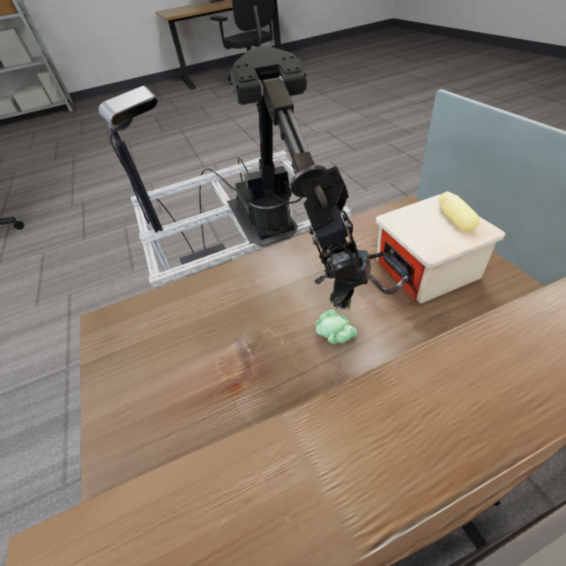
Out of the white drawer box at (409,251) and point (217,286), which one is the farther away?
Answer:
point (217,286)
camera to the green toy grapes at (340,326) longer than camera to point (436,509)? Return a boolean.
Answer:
True
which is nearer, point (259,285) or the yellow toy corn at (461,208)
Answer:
yellow toy corn at (461,208)
